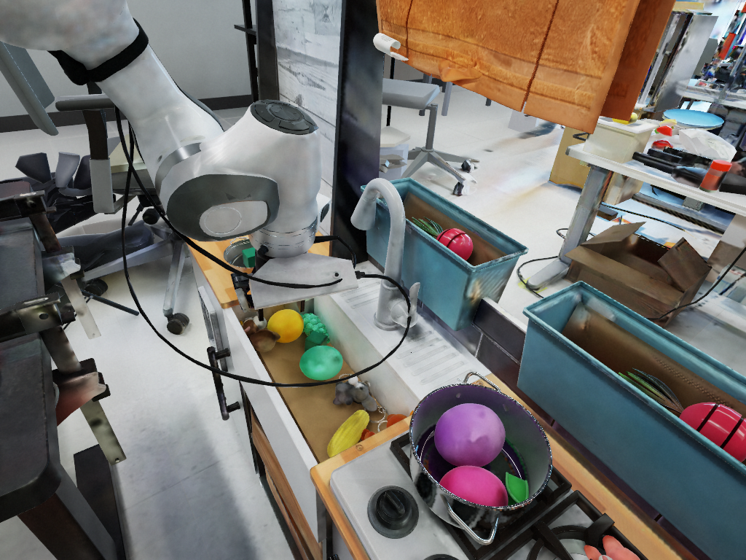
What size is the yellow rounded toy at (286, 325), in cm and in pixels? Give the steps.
Real size ≈ 5.7 cm
Opposite edges: (277, 312), (296, 339)
Size in pixels = √((296 − 277)² + (339 − 312)²) = 33 px
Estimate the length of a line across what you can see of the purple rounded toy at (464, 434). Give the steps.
Real size ≈ 6.9 cm
Opposite edges: (434, 433), (505, 436)
Size in pixels = √((505 − 434)² + (436 − 433)²) = 71 px
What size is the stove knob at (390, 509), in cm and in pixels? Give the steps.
Real size ≈ 3.6 cm
Opposite edges: (374, 509), (411, 509)
Size in pixels = 411 − 374 = 37 px
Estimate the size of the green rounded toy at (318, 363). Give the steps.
Real size ≈ 6.6 cm
Opposite edges: (299, 363), (342, 363)
Size in pixels = 342 − 299 = 43 px
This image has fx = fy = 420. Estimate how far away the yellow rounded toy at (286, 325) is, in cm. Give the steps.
Distance from the camera = focal length × real size / size in pixels = 420 × 5.7 / 33 = 72.5 cm
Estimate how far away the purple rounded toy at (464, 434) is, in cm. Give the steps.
Distance from the camera = focal length × real size / size in pixels = 420 × 6.9 / 71 = 40.8 cm
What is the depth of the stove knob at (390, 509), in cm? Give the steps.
Distance from the camera = focal length × real size / size in pixels = 420 × 3.6 / 37 = 40.9 cm
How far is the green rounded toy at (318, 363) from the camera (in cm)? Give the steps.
Distance from the camera = focal length × real size / size in pixels = 420 × 6.6 / 43 = 64.5 cm
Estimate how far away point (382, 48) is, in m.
0.495
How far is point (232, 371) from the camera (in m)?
0.866
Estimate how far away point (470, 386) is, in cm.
44.4
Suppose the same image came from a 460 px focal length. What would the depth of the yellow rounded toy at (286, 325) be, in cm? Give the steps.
Distance from the camera = focal length × real size / size in pixels = 460 × 5.7 / 33 = 79.5 cm
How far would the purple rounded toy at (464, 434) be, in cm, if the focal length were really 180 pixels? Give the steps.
Distance from the camera = focal length × real size / size in pixels = 180 × 6.9 / 71 = 17.5 cm
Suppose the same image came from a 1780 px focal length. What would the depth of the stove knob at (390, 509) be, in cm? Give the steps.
Distance from the camera = focal length × real size / size in pixels = 1780 × 3.6 / 37 = 173.2 cm
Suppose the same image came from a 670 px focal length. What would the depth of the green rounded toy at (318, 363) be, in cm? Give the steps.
Distance from the camera = focal length × real size / size in pixels = 670 × 6.6 / 43 = 102.8 cm
